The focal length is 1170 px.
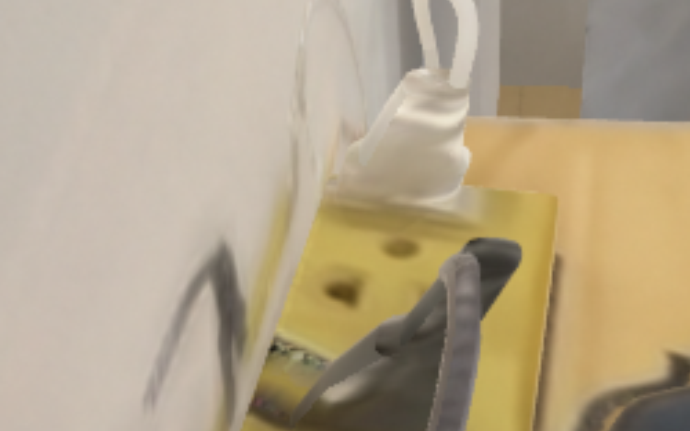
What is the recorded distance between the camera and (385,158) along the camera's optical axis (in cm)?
28.8

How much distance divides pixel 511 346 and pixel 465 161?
0.054m

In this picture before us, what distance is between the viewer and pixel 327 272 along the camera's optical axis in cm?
28.3

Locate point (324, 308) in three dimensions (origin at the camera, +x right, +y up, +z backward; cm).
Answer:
(-0.5, -2.2, -27.4)

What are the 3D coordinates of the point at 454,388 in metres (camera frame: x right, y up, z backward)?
(0.015, -0.024, -0.162)

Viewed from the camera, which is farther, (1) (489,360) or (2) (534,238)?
(2) (534,238)

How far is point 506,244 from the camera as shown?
0.195 m

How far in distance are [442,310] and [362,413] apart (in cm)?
3.9

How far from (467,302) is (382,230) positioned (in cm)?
11.8

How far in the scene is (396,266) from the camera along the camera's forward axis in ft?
0.926

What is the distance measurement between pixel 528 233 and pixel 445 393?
129 millimetres

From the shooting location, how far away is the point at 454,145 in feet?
0.928

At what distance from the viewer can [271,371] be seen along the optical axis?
0.859 ft

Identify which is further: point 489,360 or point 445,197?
point 445,197

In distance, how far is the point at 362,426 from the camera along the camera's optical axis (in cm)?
23.6

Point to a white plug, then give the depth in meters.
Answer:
(426,150), 0.283 meters

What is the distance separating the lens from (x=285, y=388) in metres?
0.258
